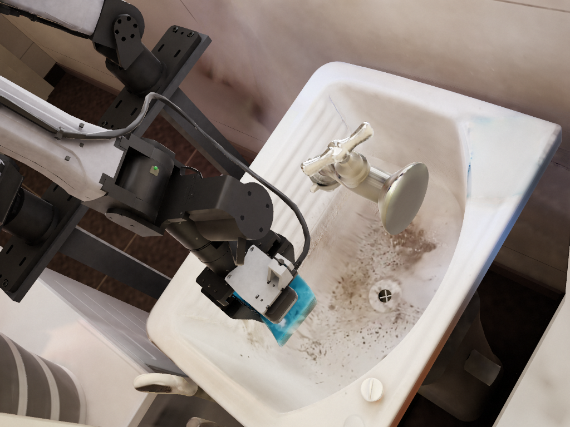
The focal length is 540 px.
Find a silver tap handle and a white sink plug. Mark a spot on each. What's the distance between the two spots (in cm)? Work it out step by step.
Silver tap handle: at (333, 151), depth ≈ 36.8 cm
White sink plug: at (373, 393), depth ≈ 61.3 cm
Offset in the image plane ≈ 25.7 cm
Depth offset = 61.3 − 36.8 = 24.5 cm
Distance = √(offset in the image plane² + depth offset²) = √(25.7² + 24.5²) = 35.5 cm
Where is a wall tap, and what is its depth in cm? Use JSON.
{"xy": [395, 195], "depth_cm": 37.1}
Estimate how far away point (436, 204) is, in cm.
93.4
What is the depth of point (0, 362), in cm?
68.0
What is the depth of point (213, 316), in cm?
80.0
